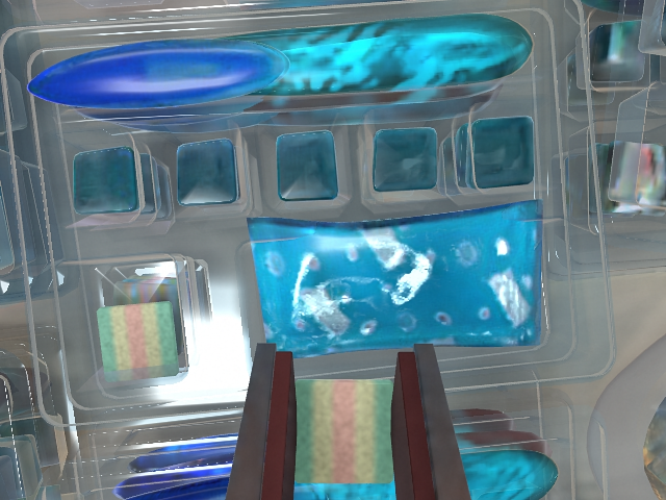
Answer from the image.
The distance between the camera and the blue packet located at [411, 290] comes out to 15 cm.
The depth at the point at [497, 322] is 15 cm.
The photo places the point at [247, 427] at a depth of 9 cm.
